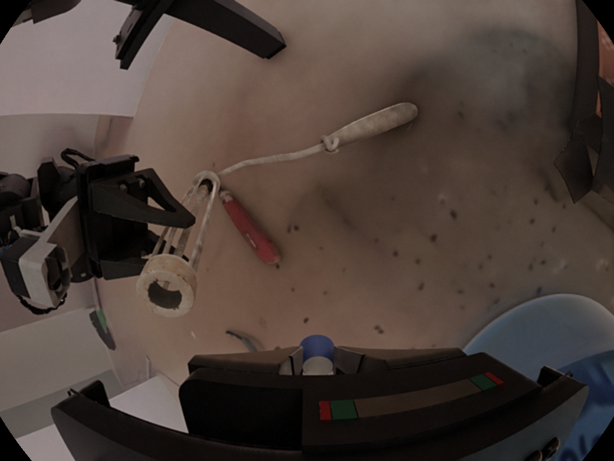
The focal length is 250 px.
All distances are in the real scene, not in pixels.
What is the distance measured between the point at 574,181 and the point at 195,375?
283 mm

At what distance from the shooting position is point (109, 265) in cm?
15.2

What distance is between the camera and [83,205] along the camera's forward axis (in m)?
0.14

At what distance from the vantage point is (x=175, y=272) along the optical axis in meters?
0.12

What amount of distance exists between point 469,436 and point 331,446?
0.065ft

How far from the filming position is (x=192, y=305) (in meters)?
0.13

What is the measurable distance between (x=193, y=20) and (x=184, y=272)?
293 millimetres

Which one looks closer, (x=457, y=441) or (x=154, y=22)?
(x=457, y=441)

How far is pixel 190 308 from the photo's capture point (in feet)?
0.42

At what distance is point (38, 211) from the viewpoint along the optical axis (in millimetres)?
128

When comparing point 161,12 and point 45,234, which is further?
point 161,12

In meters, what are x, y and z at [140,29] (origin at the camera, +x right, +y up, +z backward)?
(-0.184, 0.221, -0.164)

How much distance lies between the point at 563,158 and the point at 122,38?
0.48 m

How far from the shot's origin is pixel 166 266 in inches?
4.60

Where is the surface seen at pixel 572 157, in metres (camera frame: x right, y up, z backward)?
(0.237, 0.065, -0.121)

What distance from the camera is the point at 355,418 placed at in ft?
0.09
